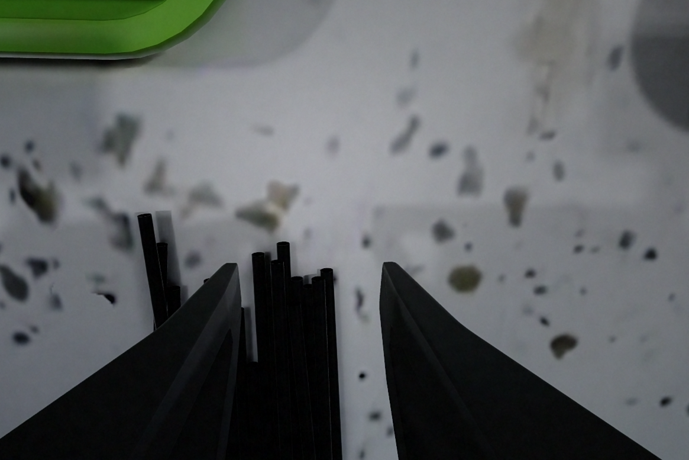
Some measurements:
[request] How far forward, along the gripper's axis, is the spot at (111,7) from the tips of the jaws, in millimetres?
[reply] 63 millimetres
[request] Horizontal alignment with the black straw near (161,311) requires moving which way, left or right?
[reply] Left
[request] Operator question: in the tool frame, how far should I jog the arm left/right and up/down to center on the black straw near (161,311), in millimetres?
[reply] Left by 52 millimetres, down by 49 millimetres
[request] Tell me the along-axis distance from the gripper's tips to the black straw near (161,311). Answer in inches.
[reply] 1.6 inches
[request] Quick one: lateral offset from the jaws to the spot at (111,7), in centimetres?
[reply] Left by 5.8 centimetres
